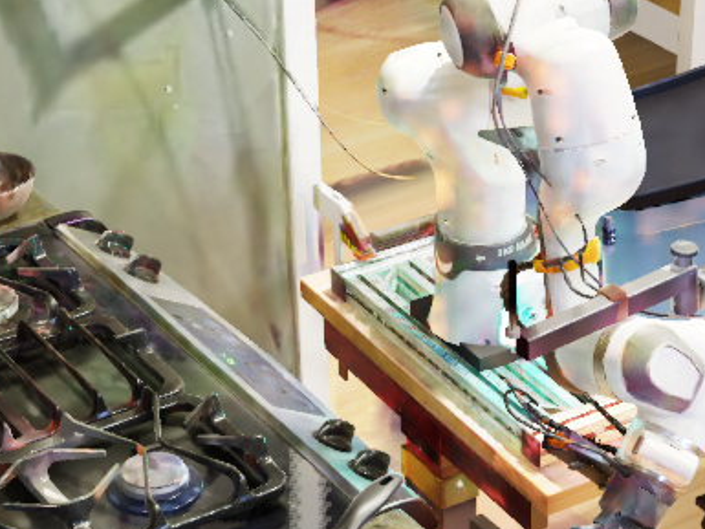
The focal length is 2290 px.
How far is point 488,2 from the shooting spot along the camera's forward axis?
2409mm

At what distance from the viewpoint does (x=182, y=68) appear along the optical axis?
11.259 feet

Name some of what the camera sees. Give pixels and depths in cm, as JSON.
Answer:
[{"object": "grate", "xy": [259, 460], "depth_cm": 247.8}]

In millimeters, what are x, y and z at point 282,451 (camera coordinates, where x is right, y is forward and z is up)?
(-77, 2548, -208)

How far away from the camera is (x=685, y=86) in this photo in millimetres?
3125

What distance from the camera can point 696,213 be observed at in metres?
2.892

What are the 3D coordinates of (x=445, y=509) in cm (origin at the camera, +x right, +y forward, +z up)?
(12.2, 299.7, -32.2)

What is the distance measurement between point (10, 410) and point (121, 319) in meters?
0.269

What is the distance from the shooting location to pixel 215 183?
3.554 metres

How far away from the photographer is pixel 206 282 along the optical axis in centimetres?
362.4

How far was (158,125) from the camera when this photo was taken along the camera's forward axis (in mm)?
3450

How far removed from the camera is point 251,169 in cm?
358.1

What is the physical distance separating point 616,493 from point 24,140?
1.213m

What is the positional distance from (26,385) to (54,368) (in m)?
0.046

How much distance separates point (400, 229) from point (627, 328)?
0.787 meters
